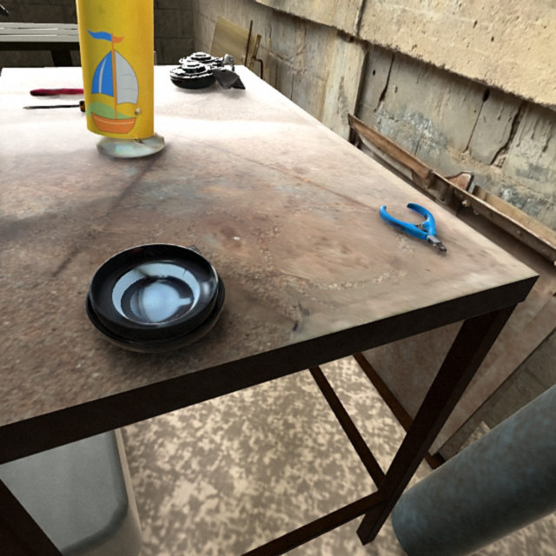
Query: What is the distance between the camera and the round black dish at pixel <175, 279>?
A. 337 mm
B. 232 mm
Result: A.
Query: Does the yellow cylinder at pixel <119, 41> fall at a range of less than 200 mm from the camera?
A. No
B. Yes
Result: A.
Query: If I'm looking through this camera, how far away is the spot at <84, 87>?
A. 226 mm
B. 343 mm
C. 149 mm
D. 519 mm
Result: D.
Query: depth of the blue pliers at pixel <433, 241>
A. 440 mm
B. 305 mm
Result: A.
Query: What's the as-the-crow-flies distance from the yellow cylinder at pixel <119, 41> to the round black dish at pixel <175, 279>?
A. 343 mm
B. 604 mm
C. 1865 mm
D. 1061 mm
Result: A.
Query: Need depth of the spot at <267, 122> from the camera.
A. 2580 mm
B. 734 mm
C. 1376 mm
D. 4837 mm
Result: B.
